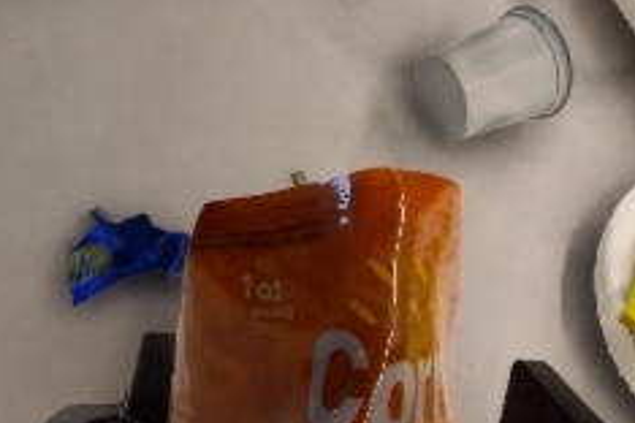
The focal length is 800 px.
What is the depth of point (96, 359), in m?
0.270
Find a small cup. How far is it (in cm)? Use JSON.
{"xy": [527, 71], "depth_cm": 31.5}
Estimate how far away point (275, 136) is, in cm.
32.7
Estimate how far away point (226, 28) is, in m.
0.350
